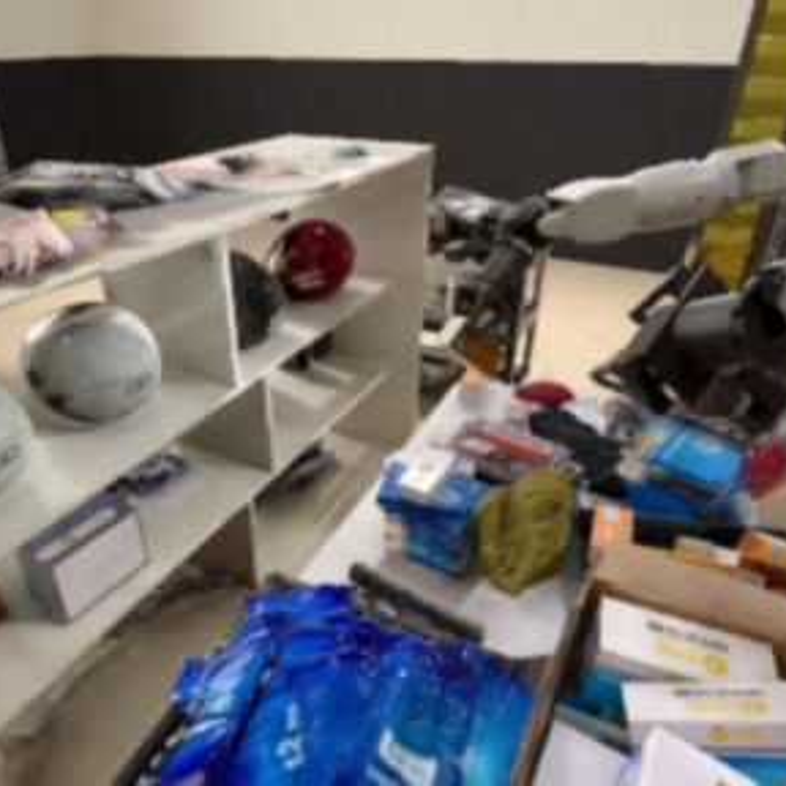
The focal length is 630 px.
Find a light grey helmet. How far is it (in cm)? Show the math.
Location: (96, 386)
Edge pixels: (19, 362), (160, 362)
Apparent size = 160 - 19 = 141 px
Actual size ≈ 27.5 cm
Distance = focal length * actual size / apparent size = 630 * 27.5 / 141 = 122.9 cm
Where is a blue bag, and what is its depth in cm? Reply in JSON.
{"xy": [246, 642], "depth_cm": 66.1}
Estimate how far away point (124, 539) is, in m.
1.327
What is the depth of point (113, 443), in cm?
127.1
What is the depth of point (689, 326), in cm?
49.7
